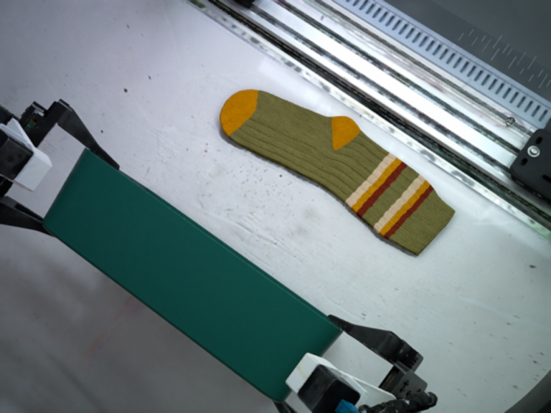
Query: Say which is more distant from the camera: the green sock at (391, 183) or the dark green plastic box at (237, 320). Answer in a sentence.
Result: The green sock is the more distant one.
Query: Tell me the distance between the dark green plastic box at (237, 320) and the green sock at (391, 183). Tell me briefly.
Result: roughly 336 mm
Query: How much distance separates the camera from the surface at (53, 162)? Tell me briefly.
Result: Maybe 849 mm.
Query: Please compute the straight-line distance between the surface at (414, 403) and the surface at (100, 388). Tell me briefly.
Result: roughly 450 mm
Query: Which is more close to camera, the surface at (390, 228) or the surface at (92, 254)? Answer in a sentence.
Result: The surface at (92, 254) is closest.
Query: From the camera's point of view, is the surface at (479, 202) more than 500 mm away? Reply YES or NO.
Result: YES
